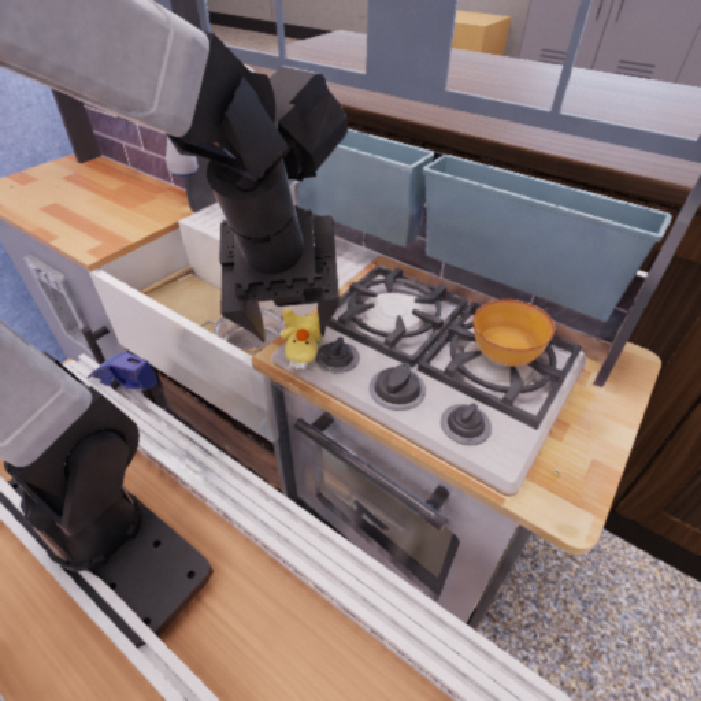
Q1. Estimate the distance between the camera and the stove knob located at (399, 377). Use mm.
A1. 483

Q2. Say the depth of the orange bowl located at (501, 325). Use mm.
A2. 541

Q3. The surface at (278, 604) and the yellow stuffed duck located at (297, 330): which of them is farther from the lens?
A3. yellow stuffed duck located at (297, 330)

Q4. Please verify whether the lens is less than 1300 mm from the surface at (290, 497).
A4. yes

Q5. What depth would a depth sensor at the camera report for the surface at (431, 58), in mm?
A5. 511

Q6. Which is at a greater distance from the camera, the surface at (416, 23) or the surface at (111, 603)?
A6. surface at (416, 23)

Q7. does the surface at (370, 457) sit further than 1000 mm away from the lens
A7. no

